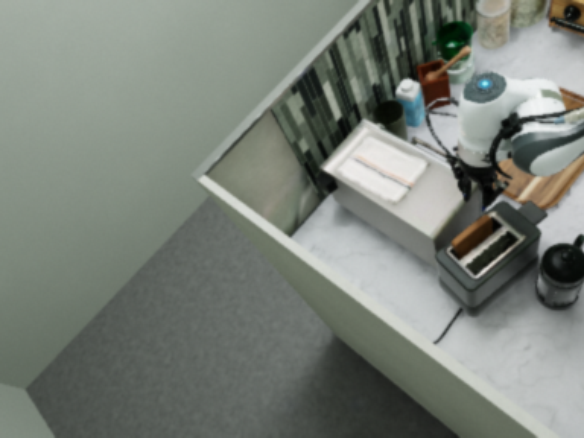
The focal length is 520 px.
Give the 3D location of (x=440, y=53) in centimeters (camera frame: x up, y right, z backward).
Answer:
(52.0, 46.7, -163.3)

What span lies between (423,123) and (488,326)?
681 mm

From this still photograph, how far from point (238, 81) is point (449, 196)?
1.658 meters

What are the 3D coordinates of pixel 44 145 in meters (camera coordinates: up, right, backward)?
(0.294, -0.983, -2.132)

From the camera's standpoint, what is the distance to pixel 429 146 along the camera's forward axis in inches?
55.44

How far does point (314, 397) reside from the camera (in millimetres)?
2235

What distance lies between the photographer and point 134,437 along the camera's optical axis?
95.19 inches

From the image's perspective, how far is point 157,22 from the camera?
2191mm

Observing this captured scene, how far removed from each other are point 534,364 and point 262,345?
4.610ft

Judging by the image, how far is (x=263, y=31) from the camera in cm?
260.7

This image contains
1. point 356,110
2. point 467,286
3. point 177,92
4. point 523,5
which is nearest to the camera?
point 467,286

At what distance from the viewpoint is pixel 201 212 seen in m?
2.908

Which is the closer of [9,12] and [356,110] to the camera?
[356,110]

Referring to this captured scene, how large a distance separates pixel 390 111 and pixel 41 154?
141.0 centimetres

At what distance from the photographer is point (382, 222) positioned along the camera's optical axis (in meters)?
1.437

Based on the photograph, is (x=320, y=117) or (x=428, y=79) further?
(x=428, y=79)

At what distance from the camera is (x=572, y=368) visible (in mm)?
1208

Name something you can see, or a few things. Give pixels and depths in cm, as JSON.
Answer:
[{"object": "coffee press lid", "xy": [574, 265], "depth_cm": 112.2}, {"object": "dark grey toaster", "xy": [498, 253], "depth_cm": 128.6}, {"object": "wooden utensil", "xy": [435, 76], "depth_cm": 158.4}]
